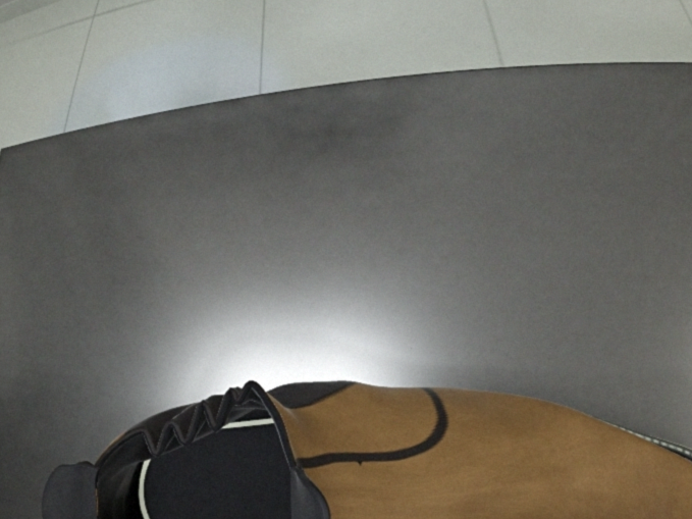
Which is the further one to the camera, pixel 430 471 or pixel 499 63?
pixel 499 63

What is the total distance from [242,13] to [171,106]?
34.5 centimetres

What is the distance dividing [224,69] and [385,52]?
0.425 m

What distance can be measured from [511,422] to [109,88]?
149.7cm

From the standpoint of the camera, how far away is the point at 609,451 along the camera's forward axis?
0.212 meters

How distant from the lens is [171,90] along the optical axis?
134.3cm

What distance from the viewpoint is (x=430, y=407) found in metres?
0.217

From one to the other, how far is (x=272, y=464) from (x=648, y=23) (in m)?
1.486

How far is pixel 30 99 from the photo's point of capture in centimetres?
143.7

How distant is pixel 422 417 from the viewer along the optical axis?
8.27 inches

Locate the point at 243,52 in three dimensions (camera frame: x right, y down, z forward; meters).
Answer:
(-0.270, -0.554, 1.345)

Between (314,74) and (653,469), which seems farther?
(314,74)

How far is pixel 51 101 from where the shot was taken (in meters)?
1.414

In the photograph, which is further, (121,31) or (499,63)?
(121,31)

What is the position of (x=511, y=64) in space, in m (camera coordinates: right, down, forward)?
(0.410, -0.473, 1.219)

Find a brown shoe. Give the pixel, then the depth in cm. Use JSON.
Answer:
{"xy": [358, 486], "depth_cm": 17.6}

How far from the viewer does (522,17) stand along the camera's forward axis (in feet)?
4.129

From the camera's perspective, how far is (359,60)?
1.281 meters
